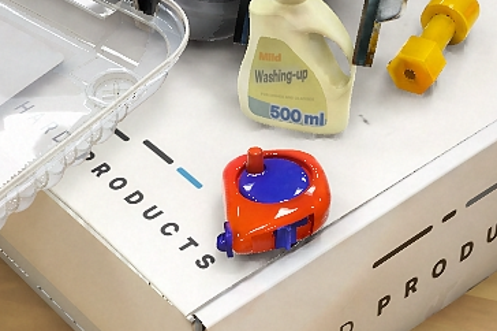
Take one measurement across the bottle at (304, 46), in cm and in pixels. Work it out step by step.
True size ≈ 5.4 cm
Opposite edges: (250, 38), (353, 54)
Apparent size = √((353 - 250)² + (54 - 38)²) = 104 px
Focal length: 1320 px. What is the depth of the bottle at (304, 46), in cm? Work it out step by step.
Depth = focal length · true size / apparent size = 1320 · 5.4 / 104 = 68.5 cm
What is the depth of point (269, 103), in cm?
70.8
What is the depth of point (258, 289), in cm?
64.2
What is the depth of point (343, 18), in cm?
78.7
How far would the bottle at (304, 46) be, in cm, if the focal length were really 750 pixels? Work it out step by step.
Depth = focal length · true size / apparent size = 750 · 5.4 / 104 = 38.9 cm
